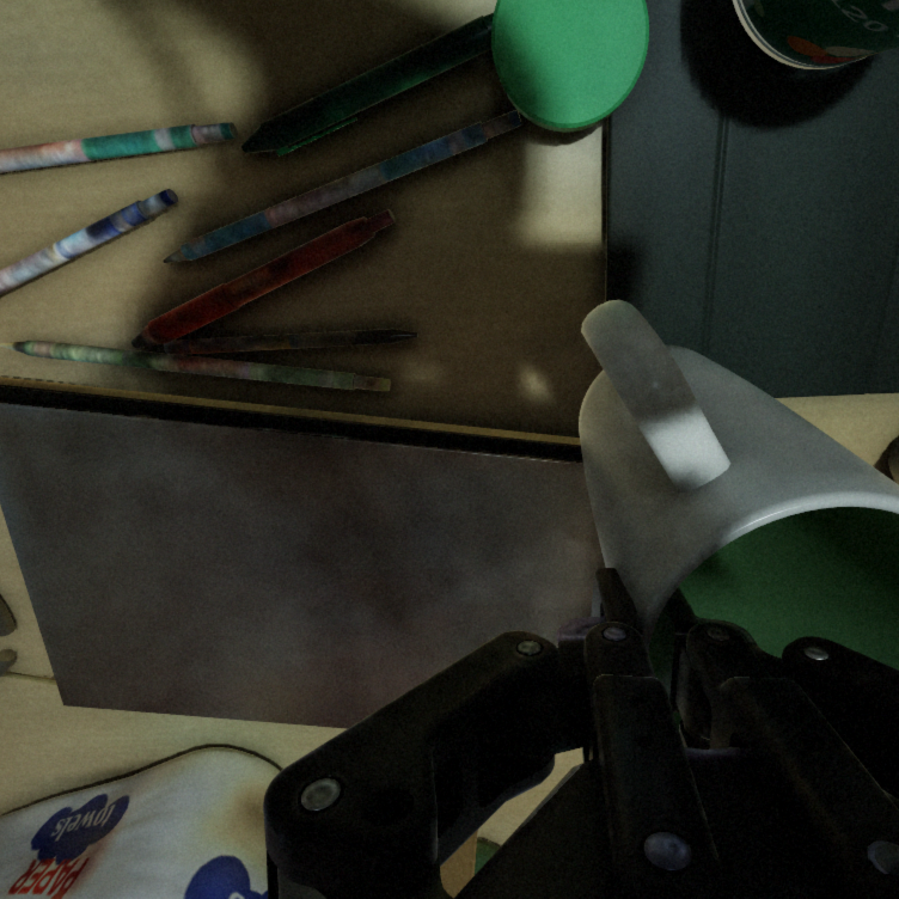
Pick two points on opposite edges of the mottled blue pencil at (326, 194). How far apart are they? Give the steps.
True size ~ 18.4 cm
Edge pixels: (163, 261), (519, 117)
Size in the image = sqrt((519 - 163)**2 + (261 - 117)**2) = 384 px
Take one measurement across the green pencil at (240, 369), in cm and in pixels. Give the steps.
True size ~ 20.2 cm
Edge pixels: (0, 344), (389, 385)
Size in the image = sqrt((389 - 0)**2 + (385 - 344)**2) = 391 px
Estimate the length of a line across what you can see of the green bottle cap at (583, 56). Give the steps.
True size ~ 5.9 cm
Edge pixels: (492, 56), (645, 56)
Size in the image = 645 - 492 = 153 px
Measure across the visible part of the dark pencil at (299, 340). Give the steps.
True size ~ 13.2 cm
Edge pixels: (163, 348), (418, 334)
Size in the image = sqrt((418 - 163)**2 + (348 - 334)**2) = 255 px
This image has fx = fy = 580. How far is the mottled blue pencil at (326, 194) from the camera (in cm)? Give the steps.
Distance from the camera = focal length * true size / size in the image = 580 * 18.4 / 384 = 27.8 cm
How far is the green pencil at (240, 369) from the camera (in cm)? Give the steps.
Distance from the camera = focal length * true size / size in the image = 580 * 20.2 / 391 = 30.0 cm
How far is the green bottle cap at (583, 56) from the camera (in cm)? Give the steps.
Distance from the camera = focal length * true size / size in the image = 580 * 5.9 / 153 = 22.4 cm
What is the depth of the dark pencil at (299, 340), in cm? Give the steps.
Distance from the camera = focal length * true size / size in the image = 580 * 13.2 / 255 = 30.0 cm
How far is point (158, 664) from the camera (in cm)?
37.6
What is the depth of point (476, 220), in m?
0.281
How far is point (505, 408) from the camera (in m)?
0.323
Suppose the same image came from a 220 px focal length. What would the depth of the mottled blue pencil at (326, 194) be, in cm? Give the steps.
Distance from the camera = focal length * true size / size in the image = 220 * 18.4 / 384 = 10.5 cm
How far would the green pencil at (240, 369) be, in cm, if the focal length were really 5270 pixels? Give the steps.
Distance from the camera = focal length * true size / size in the image = 5270 * 20.2 / 391 = 272.3 cm
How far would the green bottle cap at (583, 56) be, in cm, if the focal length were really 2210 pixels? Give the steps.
Distance from the camera = focal length * true size / size in the image = 2210 * 5.9 / 153 = 85.2 cm
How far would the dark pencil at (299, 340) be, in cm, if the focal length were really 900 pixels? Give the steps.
Distance from the camera = focal length * true size / size in the image = 900 * 13.2 / 255 = 46.6 cm
